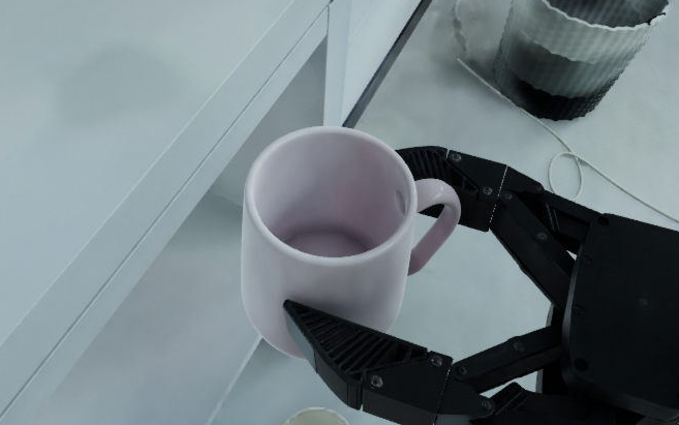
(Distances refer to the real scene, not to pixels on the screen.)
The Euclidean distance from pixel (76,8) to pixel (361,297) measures 17.3 centimeters.
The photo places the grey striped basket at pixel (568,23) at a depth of 162.2 centimeters.
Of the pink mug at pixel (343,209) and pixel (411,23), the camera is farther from pixel (411,23).
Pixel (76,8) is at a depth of 25.1 centimeters.
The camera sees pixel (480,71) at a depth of 208.1 centimeters.
